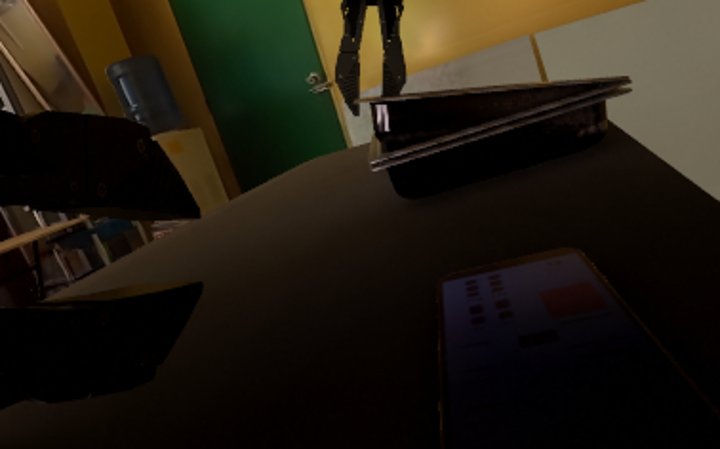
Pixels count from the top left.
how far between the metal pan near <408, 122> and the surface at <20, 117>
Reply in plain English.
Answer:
Roughly 374mm in a straight line.
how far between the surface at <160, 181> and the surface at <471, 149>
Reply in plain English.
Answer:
Roughly 347mm in a straight line.
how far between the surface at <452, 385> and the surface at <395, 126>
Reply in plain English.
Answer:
Roughly 325mm in a straight line.
